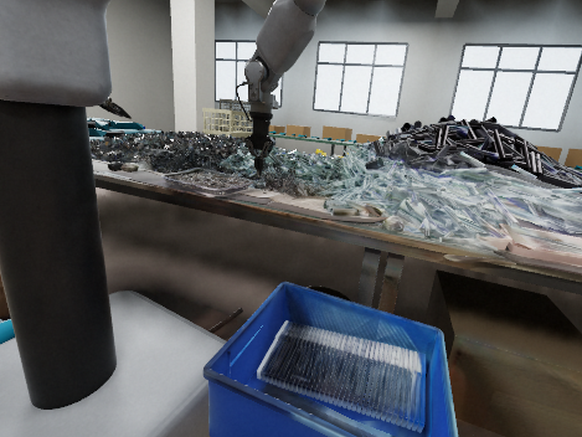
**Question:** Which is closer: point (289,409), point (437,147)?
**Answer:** Point (289,409)

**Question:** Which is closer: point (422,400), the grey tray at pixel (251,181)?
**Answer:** Point (422,400)

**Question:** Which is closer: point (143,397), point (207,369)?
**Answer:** Point (207,369)

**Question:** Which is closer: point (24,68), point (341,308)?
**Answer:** Point (24,68)

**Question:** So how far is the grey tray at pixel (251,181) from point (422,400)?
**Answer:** Roughly 73.2 centimeters

